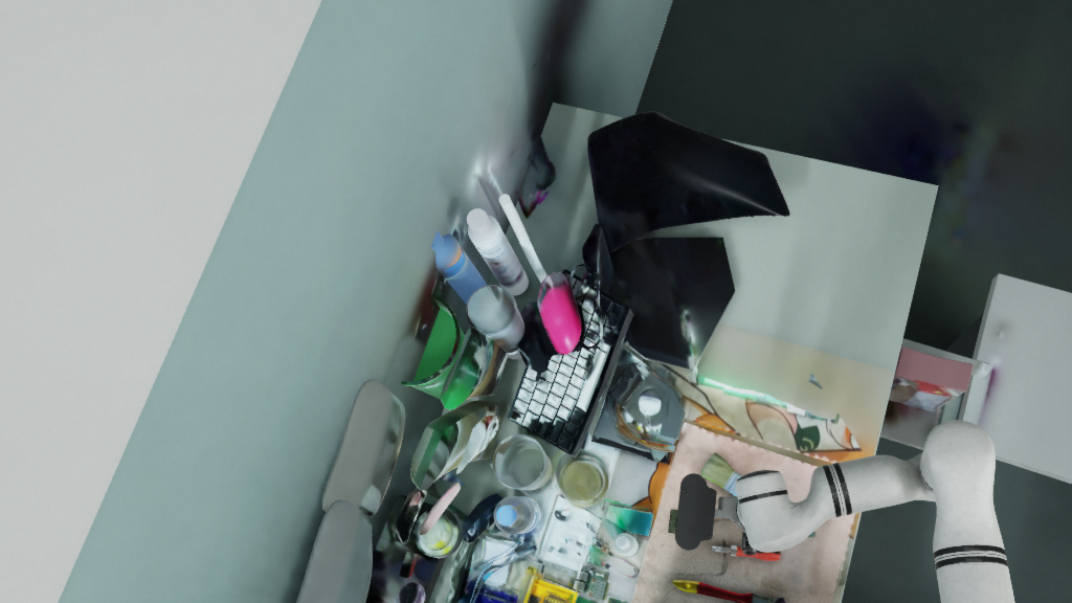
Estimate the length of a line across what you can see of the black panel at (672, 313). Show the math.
True span ≈ 23.2 cm
Endpoints: (672, 237), (672, 366)
Span in the image = 366 − 237 = 129 px
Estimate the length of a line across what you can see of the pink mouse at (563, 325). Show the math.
True span ≈ 13.0 cm
Endpoints: (541, 283), (578, 351)
Span in the image = √((578 − 541)² + (351 − 283)²) = 77 px
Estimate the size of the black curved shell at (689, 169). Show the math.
True span ≈ 29.0 cm
Endpoints: (593, 189), (764, 154)
Span in the image = √((764 − 593)² + (189 − 154)²) = 175 px
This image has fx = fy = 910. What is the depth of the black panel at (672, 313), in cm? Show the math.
Depth = focal length × true span ÷ span in the image = 910 × 23.2 ÷ 129 = 163.7 cm
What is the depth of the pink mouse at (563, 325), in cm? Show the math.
Depth = focal length × true span ÷ span in the image = 910 × 13.0 ÷ 77 = 153.6 cm
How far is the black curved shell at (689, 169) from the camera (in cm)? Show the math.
Depth = focal length × true span ÷ span in the image = 910 × 29.0 ÷ 175 = 150.8 cm
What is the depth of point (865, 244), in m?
1.576
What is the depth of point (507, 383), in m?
1.609
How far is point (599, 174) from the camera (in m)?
1.570
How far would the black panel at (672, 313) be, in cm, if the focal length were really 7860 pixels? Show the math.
Depth = focal length × true span ÷ span in the image = 7860 × 23.2 ÷ 129 = 1413.6 cm
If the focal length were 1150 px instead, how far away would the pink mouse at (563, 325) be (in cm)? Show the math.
Depth = focal length × true span ÷ span in the image = 1150 × 13.0 ÷ 77 = 194.2 cm
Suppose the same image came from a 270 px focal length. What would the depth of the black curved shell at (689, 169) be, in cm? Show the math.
Depth = focal length × true span ÷ span in the image = 270 × 29.0 ÷ 175 = 44.7 cm
